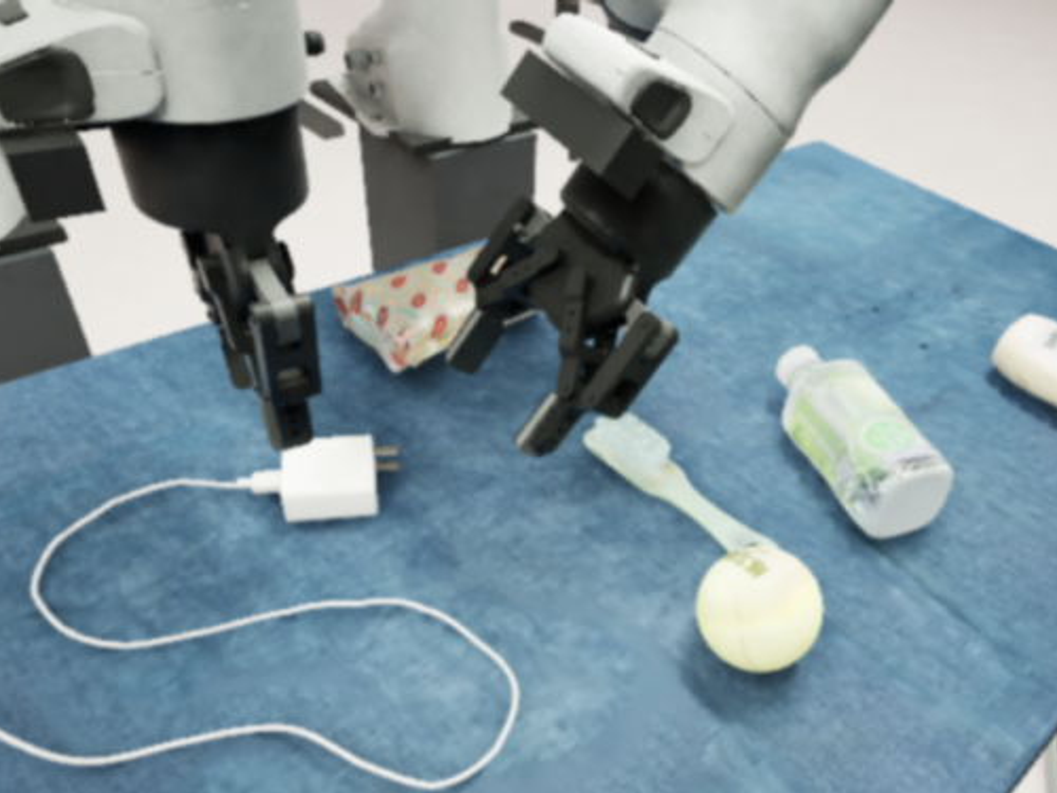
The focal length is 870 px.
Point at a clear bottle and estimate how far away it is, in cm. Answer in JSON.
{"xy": [884, 468], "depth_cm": 52.3}
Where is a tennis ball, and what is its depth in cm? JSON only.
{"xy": [759, 614], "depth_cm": 42.4}
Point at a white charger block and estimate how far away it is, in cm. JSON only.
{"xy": [318, 485], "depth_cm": 49.4}
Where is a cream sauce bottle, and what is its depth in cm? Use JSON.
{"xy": [1055, 360], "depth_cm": 65.7}
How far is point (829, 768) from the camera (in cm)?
43.0
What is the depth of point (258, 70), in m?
0.333
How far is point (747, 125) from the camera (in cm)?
41.9
